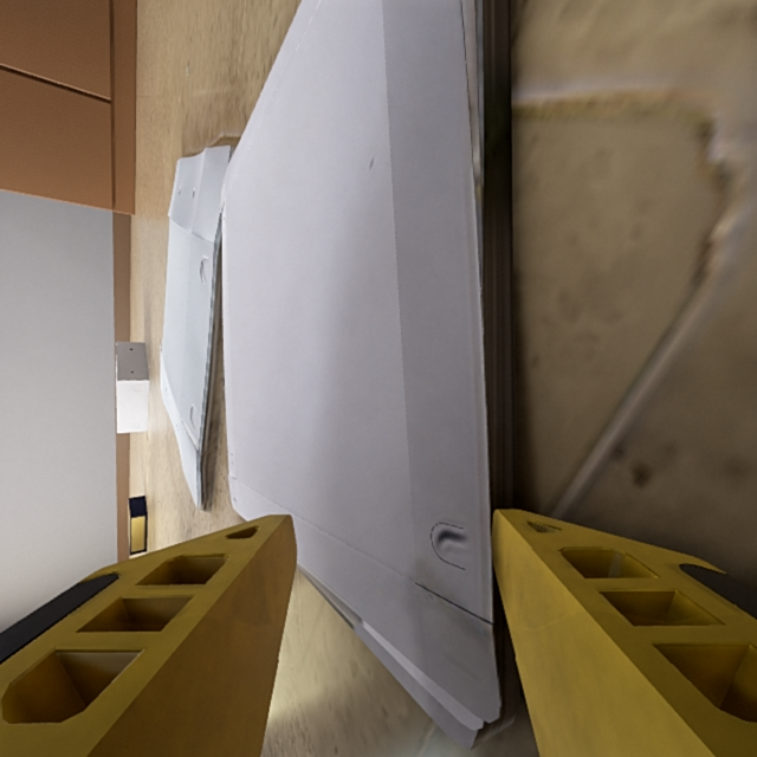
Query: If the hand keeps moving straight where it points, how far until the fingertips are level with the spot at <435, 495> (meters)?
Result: 0.01 meters.
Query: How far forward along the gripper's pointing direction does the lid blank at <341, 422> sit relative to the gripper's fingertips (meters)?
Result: 0.05 meters.
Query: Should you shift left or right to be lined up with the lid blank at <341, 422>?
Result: Left.
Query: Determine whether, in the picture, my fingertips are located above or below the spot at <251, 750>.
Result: Above.
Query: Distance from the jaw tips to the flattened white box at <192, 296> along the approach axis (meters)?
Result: 0.32 meters.
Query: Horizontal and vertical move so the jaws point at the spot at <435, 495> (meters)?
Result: 0.01 meters right, 0.00 meters up.
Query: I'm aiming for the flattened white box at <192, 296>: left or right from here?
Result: Left.
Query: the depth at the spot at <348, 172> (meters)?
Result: 0.13 meters.
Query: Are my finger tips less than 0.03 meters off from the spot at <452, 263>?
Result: No.
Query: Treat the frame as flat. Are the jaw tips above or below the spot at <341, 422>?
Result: Below.
